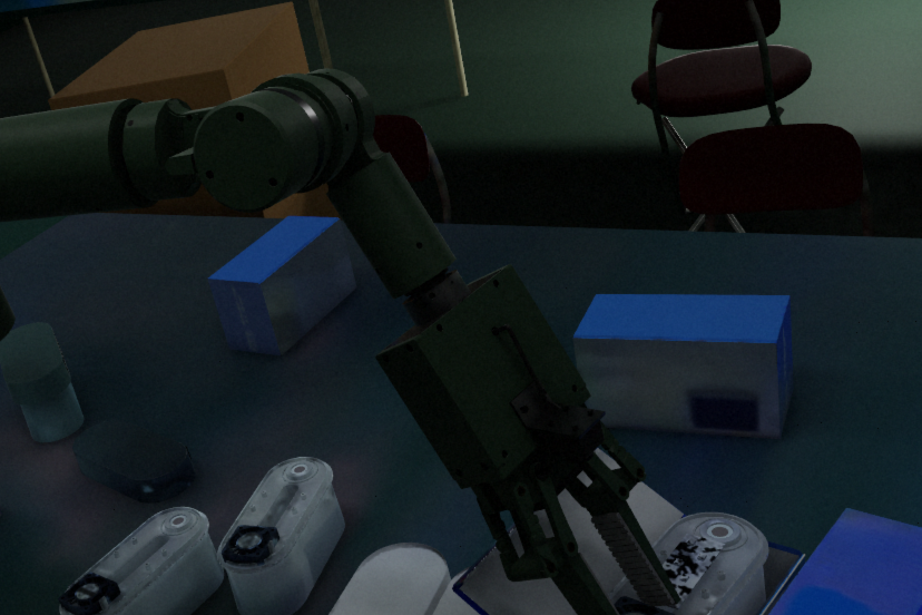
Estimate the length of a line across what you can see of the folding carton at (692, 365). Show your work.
Physical span ≈ 18.9 cm
Edges: (577, 364), (792, 367)
Apparent span = √((792 − 577)² + (367 − 364)²) = 215 px
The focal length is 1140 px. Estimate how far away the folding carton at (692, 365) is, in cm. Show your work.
Distance from the camera = focal length × physical span ÷ apparent span = 1140 × 18.9 ÷ 215 = 100.2 cm
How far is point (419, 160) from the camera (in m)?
2.166
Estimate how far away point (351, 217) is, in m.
0.643
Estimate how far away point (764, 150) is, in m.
1.721
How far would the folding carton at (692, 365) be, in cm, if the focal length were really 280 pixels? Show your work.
Distance from the camera = focal length × physical span ÷ apparent span = 280 × 18.9 ÷ 215 = 24.6 cm
